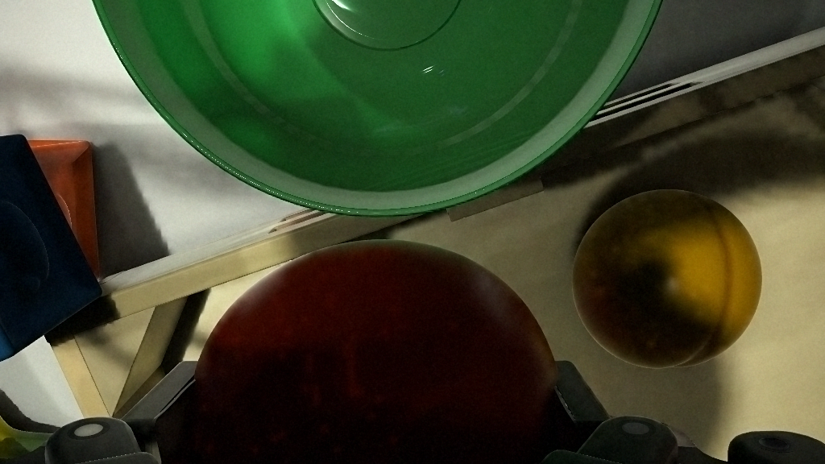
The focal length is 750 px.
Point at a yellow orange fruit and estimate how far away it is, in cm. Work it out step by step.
Position in the image: (635, 292)
Opposite edges: (572, 279), (761, 279)
Apparent size = 761 - 572 = 189 px
Real size: about 5.8 cm
Depth = focal length * real size / apparent size = 750 * 5.8 / 189 = 23.0 cm
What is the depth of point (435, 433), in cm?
11.6
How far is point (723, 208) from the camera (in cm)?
24.0
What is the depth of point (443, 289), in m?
0.13
